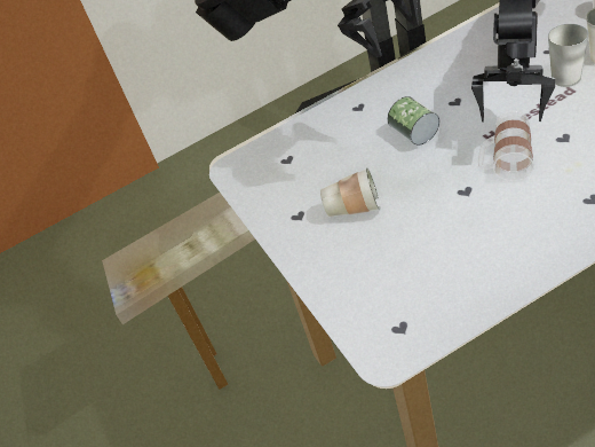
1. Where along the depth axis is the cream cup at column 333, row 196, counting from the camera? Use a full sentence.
The distance between the lens and the cream cup at column 333, row 196 is 146 centimetres.
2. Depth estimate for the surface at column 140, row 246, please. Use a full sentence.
Relative to the camera, the surface at column 140, row 246 sits at a depth of 189 centimetres.
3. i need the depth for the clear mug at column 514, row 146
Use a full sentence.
From the look of it, the clear mug at column 514, row 146 is 143 centimetres from the camera.
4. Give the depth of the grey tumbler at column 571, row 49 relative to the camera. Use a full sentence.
The camera is separated from the grey tumbler at column 571, row 49 by 153 centimetres.
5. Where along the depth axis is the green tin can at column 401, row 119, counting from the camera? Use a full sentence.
From the viewpoint of this photo, the green tin can at column 401, row 119 is 156 centimetres away.
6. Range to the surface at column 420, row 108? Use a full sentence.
The camera is separated from the surface at column 420, row 108 by 155 centimetres.
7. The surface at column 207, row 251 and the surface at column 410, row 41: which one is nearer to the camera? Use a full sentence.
In this photo, of the surface at column 207, row 251 and the surface at column 410, row 41, the one closer to the camera is the surface at column 207, row 251.
